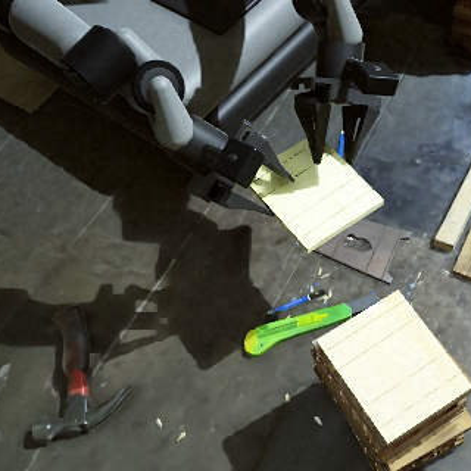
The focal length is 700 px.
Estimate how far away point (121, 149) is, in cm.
119.6
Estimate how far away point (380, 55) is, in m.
1.270
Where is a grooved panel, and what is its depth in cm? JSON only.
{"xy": [387, 236], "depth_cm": 105.5}
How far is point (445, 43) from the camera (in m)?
1.255
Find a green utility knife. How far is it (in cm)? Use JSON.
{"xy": [287, 327], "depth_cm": 98.4}
